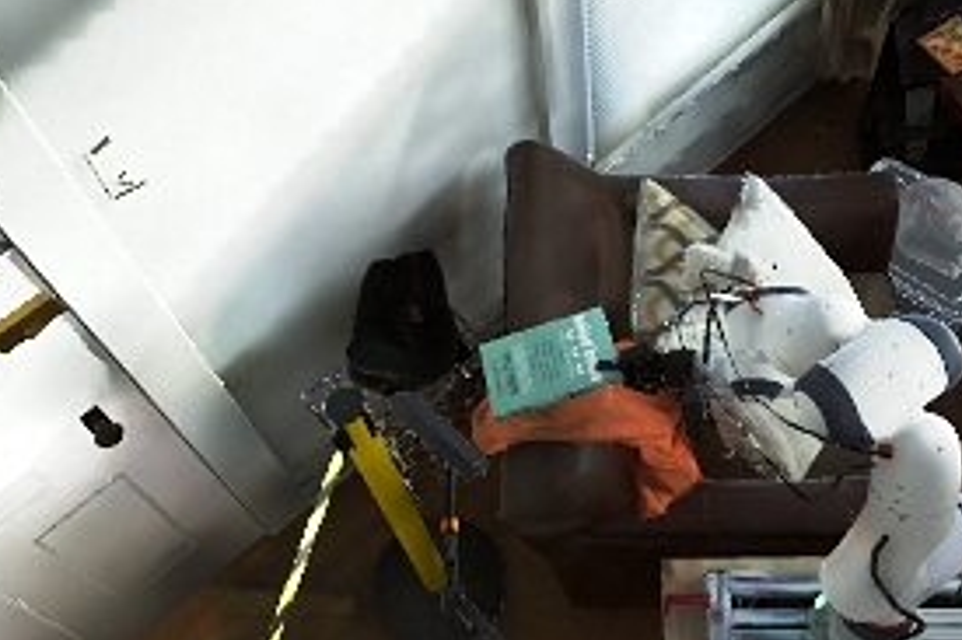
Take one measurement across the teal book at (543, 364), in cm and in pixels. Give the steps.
Physical size: about 23.5 cm
Endpoints: (486, 383), (611, 344)
Size in the image = sqrt((611 - 486)^2 + (383 - 344)^2) = 131 px
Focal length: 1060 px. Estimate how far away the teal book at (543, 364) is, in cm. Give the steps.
Depth = focal length * physical size / size in the image = 1060 * 23.5 / 131 = 190.2 cm
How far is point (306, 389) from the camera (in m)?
2.477
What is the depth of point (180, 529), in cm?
245.0
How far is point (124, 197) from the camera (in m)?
1.736
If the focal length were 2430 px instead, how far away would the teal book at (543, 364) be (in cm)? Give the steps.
Depth = focal length * physical size / size in the image = 2430 * 23.5 / 131 = 435.9 cm
